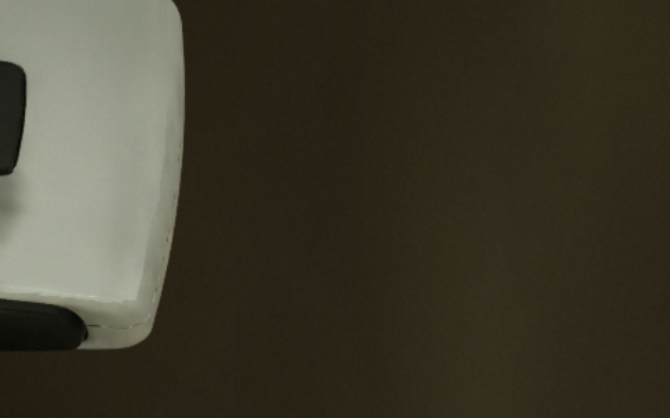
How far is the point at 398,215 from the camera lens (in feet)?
6.584

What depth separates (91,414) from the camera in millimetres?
2578

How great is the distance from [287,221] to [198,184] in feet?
0.555

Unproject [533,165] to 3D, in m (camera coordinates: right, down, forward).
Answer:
(0.096, -0.021, 1.831)

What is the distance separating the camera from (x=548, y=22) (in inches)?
71.21

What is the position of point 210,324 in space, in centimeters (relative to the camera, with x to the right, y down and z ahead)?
(-7.7, 7.1, 232.0)

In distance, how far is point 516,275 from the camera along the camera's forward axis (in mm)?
1855

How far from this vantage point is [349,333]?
2083mm

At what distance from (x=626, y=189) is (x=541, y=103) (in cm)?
10.6

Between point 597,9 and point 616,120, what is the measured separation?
5.5 centimetres

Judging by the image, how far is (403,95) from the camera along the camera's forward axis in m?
1.994

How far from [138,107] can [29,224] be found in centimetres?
3.0

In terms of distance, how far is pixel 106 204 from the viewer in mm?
643

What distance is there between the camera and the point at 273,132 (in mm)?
2197

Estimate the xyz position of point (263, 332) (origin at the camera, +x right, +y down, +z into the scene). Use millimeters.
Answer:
(-42, 73, 2224)

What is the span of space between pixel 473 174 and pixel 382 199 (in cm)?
13.2

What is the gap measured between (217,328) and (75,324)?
65.54 inches

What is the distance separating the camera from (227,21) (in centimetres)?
227.2
